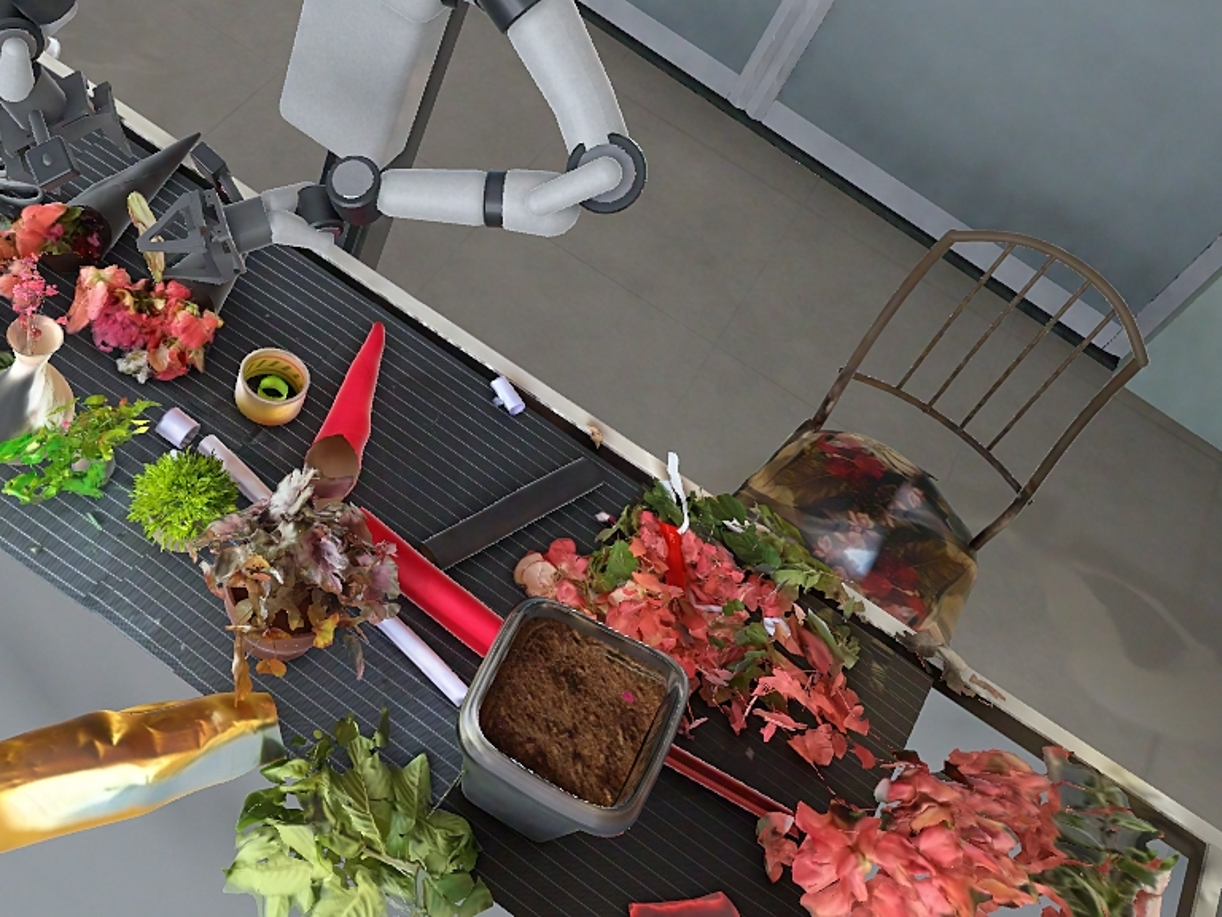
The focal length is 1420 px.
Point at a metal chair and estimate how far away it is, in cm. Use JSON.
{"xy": [864, 511], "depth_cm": 241.4}
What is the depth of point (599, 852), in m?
1.575
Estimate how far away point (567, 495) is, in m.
1.800
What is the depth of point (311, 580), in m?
1.475
